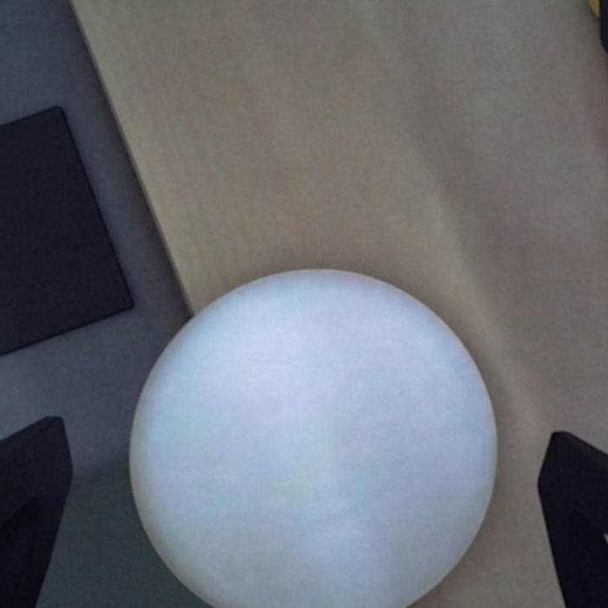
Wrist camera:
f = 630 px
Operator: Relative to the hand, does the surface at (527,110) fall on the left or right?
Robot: Right
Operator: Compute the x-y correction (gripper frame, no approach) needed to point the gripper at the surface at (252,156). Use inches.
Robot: 0.5 in to the left, 1.6 in up
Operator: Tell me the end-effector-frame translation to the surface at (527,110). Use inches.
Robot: 2.0 in to the right, 2.0 in up, 2.3 in forward
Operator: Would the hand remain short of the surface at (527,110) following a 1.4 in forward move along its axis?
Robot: Yep
